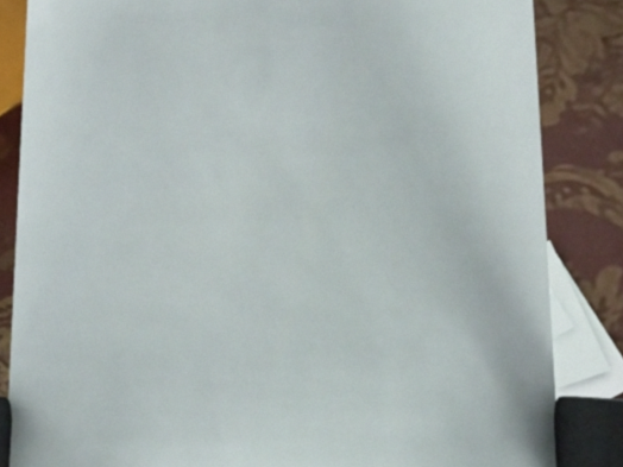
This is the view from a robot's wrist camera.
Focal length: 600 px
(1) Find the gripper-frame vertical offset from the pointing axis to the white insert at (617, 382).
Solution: The up/down move of the end effector in its own frame that lines it up with the white insert at (617, 382) is 3.7 inches down.
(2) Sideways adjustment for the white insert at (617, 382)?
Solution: The side-to-side move that centers the gripper on the white insert at (617, 382) is 7.6 inches right.
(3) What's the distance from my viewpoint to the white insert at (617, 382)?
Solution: Relative to the camera, the white insert at (617, 382) sits at a depth of 14.4 inches.
